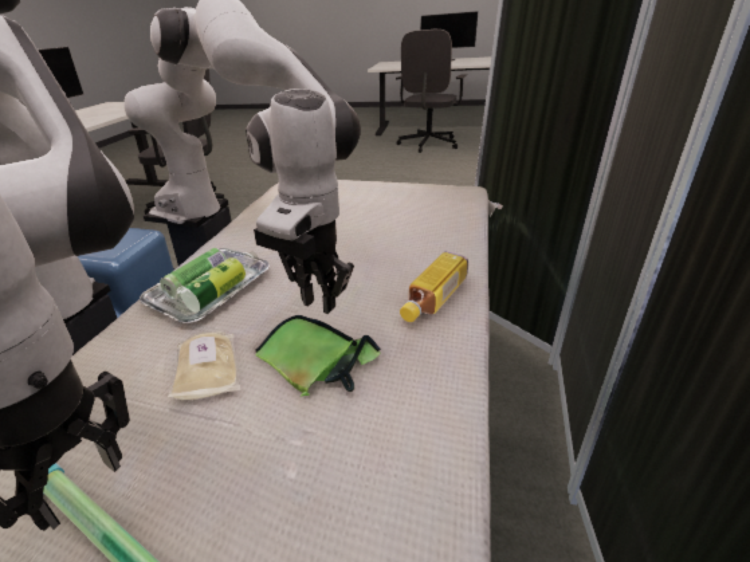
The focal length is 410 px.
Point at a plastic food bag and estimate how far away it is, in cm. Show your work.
Position in the image: (205, 377)
Opposite edges: (174, 369), (236, 360)
Size in pixels = √((236 - 174)² + (369 - 360)²) = 63 px
True size ≈ 9.9 cm
Depth = focal length · true size / size in pixels = 410 · 9.9 / 63 = 64.4 cm
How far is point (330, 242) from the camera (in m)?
0.614
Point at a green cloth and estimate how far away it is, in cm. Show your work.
Position in the image: (313, 348)
Opposite edges: (290, 384), (339, 331)
Size in pixels = √((339 - 290)² + (384 - 331)²) = 72 px
True size ≈ 12.3 cm
Depth = focal length · true size / size in pixels = 410 · 12.3 / 72 = 70.0 cm
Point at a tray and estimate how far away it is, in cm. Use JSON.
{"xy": [165, 306], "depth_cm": 87.2}
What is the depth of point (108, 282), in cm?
102.0
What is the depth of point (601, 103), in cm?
117.9
